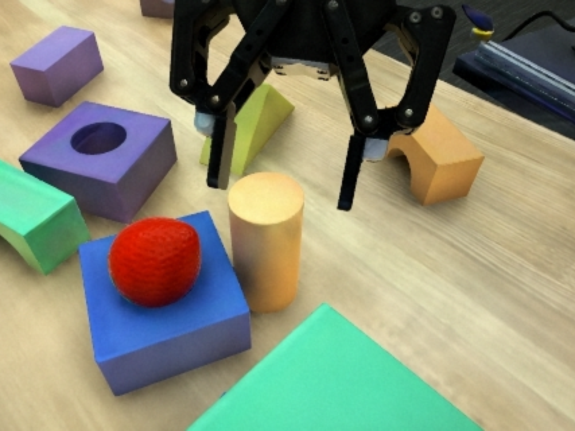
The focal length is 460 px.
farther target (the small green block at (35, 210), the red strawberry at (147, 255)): the small green block
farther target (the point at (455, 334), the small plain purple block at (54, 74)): the small plain purple block at (54, 74)
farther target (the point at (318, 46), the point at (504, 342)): the point at (504, 342)
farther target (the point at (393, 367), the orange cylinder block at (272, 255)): the orange cylinder block at (272, 255)
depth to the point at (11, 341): 25.0 cm
